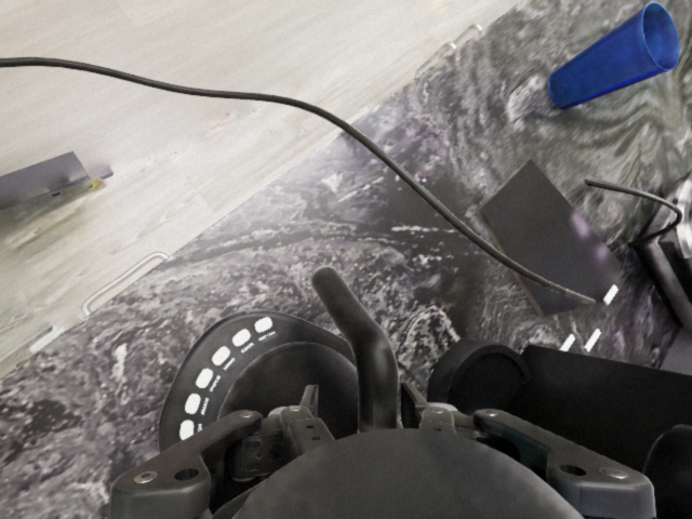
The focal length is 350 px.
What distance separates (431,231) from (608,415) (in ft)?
0.805

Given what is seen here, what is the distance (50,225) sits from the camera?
3.255 feet

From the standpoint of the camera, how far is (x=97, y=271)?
3.389ft

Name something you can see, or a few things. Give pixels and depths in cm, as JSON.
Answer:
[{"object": "silver handle", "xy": [138, 265], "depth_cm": 40.3}, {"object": "blue cup", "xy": [613, 68], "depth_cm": 43.3}, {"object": "power cord", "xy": [430, 199], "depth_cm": 34.3}]

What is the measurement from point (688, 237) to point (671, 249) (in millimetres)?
48

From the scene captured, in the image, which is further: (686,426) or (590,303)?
(590,303)

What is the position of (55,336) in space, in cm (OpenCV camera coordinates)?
(-84.1, 22.3, 98.3)

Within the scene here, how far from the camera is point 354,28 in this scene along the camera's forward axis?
1437mm

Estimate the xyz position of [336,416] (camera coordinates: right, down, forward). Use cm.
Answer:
(-0.5, 9.0, 19.8)

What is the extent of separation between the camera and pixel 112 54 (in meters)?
1.080

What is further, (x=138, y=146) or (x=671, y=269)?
(x=138, y=146)

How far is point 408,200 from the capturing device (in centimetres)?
40.3

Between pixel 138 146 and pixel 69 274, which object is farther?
pixel 138 146

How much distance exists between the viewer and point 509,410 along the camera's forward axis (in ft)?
1.321

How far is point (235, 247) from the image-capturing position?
0.323 m

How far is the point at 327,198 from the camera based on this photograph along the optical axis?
14.29 inches

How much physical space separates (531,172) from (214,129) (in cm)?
106.2

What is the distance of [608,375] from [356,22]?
156.6cm
